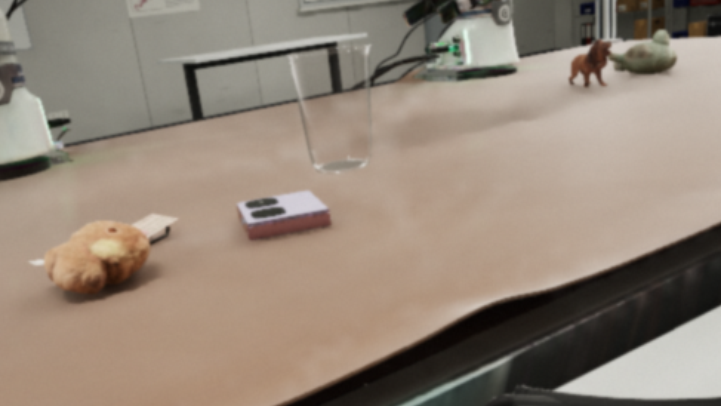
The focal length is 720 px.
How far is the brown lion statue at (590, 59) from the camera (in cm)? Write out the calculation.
Real span: about 7.6 cm
Edge pixels: (586, 87), (593, 44)
Apparent span = sqrt((593 - 586)^2 + (87 - 44)^2) = 44 px
Distance from the camera = focal length * real span / apparent span = 720 * 7.6 / 44 = 124.4 cm
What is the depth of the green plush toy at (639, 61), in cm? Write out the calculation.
Real span: about 10.1 cm
Edge pixels: (618, 72), (668, 47)
Apparent span = sqrt((668 - 618)^2 + (72 - 47)^2) = 56 px
Distance from the camera = focal length * real span / apparent span = 720 * 10.1 / 56 = 129.9 cm
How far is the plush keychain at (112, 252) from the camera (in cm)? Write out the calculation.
Real span: about 5.0 cm
Edge pixels: (92, 222), (128, 276)
Apparent span = sqrt((128 - 92)^2 + (276 - 222)^2) = 65 px
Distance from the camera = focal length * real span / apparent span = 720 * 5.0 / 65 = 55.4 cm
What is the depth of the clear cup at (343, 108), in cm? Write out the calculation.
Real span: about 8.0 cm
Edge pixels: (300, 114), (369, 106)
Apparent span = sqrt((369 - 300)^2 + (114 - 106)^2) = 69 px
Distance from the camera = focal length * real span / apparent span = 720 * 8.0 / 69 = 83.5 cm
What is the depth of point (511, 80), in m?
1.509
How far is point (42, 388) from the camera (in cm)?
40.9
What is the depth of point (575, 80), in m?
1.386
